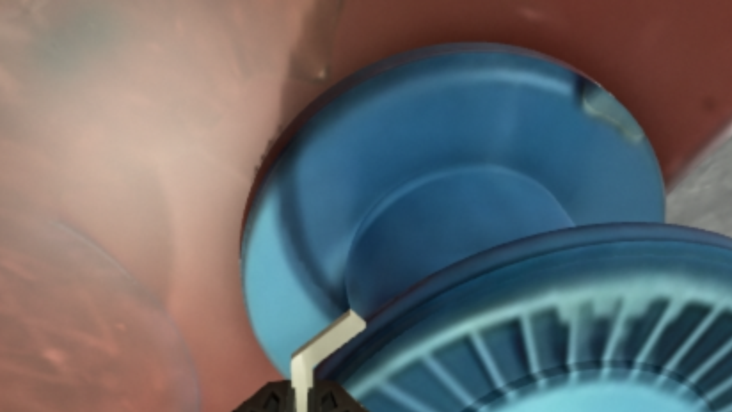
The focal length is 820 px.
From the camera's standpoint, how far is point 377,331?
144mm

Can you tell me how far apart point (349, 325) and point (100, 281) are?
0.482ft

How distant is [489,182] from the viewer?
0.722ft

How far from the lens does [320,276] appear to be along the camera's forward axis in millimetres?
241

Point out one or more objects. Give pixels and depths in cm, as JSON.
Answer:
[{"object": "bent white strip", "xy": [301, 375], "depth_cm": 12.1}]

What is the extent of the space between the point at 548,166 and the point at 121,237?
0.408 feet

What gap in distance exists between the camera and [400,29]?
21.7cm

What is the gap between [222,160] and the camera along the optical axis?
0.23 metres

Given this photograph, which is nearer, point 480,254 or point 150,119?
point 480,254

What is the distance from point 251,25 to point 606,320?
115 millimetres

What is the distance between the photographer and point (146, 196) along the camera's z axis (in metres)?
0.23

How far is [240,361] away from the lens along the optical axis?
0.27m

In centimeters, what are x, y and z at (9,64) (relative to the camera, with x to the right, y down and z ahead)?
(-9.0, -3.6, 20.4)

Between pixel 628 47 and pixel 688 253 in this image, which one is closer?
pixel 688 253

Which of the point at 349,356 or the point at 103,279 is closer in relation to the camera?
the point at 349,356

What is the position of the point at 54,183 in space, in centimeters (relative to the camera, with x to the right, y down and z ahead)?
(-8.6, -0.6, 22.3)

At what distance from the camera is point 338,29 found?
0.703 ft

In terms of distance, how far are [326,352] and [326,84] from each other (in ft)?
0.38
